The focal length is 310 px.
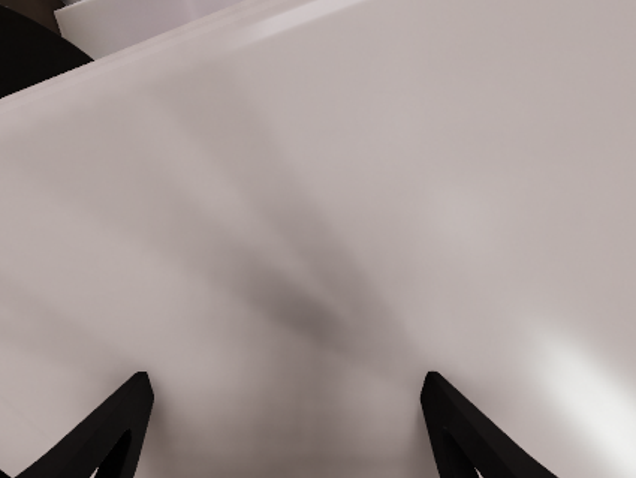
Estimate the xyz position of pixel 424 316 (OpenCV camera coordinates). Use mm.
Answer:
(29, 22, 95)

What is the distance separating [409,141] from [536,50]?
0.027 m

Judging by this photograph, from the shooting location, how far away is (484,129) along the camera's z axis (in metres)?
0.069

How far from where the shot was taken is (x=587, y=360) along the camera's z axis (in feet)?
0.358

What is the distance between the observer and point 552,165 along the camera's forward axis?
75 mm

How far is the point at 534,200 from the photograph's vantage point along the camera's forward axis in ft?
0.258

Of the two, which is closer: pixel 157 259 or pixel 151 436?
pixel 157 259

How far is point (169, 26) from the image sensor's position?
0.853 meters

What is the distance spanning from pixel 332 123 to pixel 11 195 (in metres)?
0.077

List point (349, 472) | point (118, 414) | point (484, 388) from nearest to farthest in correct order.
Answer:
point (118, 414), point (484, 388), point (349, 472)

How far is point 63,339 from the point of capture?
3.49 inches

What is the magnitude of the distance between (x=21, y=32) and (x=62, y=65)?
0.030m

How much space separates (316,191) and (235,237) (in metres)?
0.023

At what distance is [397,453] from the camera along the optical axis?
0.426 feet

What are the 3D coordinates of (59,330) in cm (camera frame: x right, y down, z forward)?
(-7.8, 2.7, 8.7)

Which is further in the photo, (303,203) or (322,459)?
(322,459)

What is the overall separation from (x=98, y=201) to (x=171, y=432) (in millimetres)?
93

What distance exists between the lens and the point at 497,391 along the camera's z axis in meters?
0.114

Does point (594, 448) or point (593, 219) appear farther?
point (594, 448)

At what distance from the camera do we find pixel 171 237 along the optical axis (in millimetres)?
75

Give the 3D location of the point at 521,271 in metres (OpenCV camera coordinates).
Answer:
(0.053, 0.008, 0.089)

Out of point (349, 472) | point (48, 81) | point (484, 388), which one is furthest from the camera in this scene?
point (349, 472)
